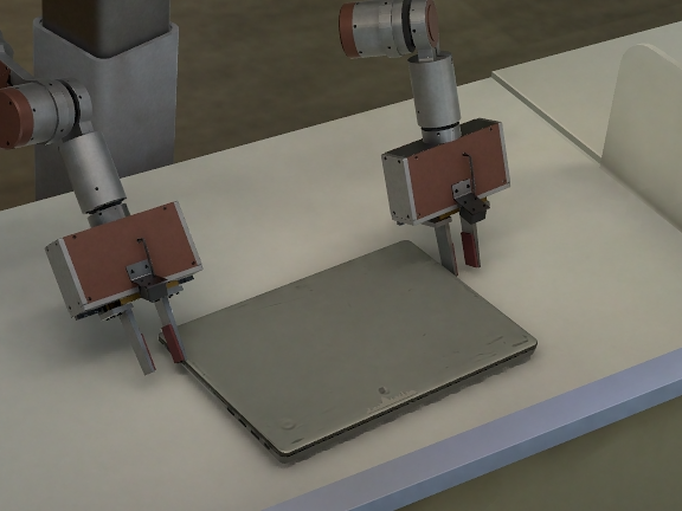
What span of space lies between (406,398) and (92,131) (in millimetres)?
452

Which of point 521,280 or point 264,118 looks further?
point 264,118

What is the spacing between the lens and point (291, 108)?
13.207ft

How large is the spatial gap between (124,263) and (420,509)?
1.887ft

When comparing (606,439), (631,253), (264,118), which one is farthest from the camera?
(264,118)

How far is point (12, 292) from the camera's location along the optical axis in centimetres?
223.2

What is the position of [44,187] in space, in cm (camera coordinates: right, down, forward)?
(-40.2, -9.2, 261.0)

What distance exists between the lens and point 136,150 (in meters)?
2.542

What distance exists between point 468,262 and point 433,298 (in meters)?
0.100

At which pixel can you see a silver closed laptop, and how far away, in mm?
(409, 318), 2219 mm

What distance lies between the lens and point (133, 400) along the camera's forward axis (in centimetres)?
209.7

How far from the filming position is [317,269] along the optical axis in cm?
231.8

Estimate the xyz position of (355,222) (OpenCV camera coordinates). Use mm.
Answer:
(19, -41, 2403)

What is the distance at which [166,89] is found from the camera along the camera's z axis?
2530 millimetres

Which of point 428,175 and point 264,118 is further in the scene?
point 264,118

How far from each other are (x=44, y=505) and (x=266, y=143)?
28.84 inches

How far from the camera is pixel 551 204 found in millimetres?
2473

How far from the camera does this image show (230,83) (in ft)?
13.403
